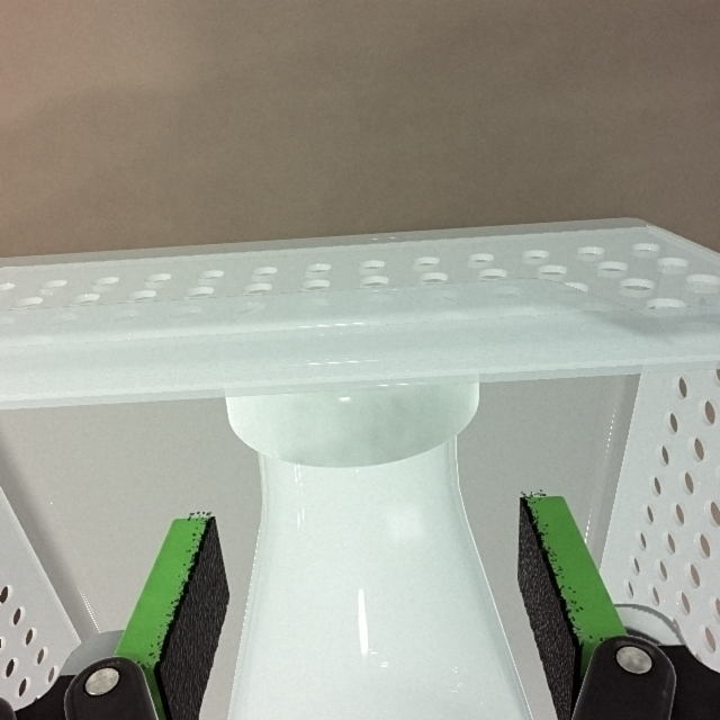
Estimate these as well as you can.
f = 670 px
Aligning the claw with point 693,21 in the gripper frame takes 7 cm to the right and 11 cm up.
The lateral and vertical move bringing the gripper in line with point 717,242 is 8 cm to the right and 6 cm up.
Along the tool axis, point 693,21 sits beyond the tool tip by 3 cm.
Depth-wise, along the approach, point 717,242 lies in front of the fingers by 4 cm.
